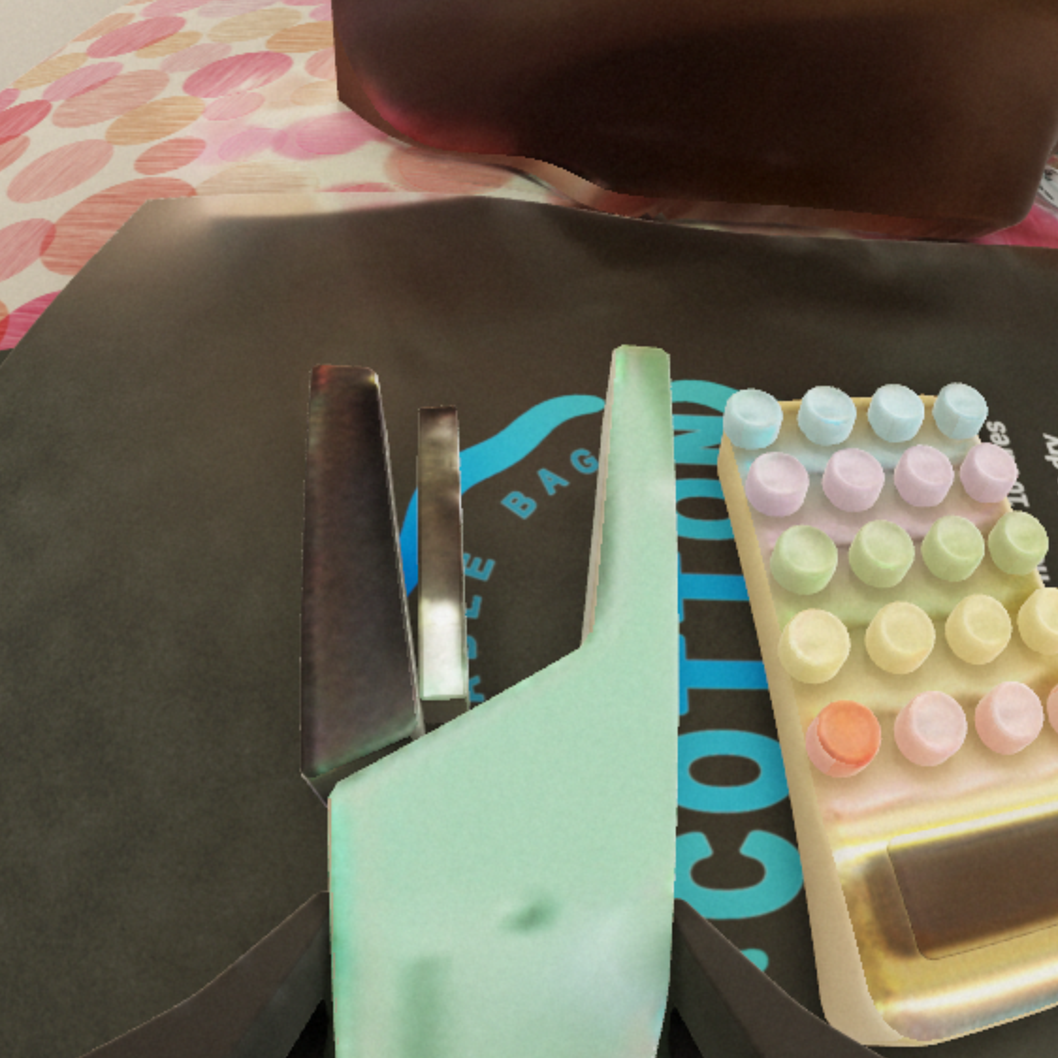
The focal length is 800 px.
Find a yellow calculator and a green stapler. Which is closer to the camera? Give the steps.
Yellow calculator: at (923, 844), depth ≈ 12.2 cm
Green stapler: at (522, 938), depth ≈ 8.8 cm
Depths: 8.8 < 12.2
Closer: green stapler
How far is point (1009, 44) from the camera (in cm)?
19.5
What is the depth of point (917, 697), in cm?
13.2
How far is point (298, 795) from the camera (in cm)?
15.3
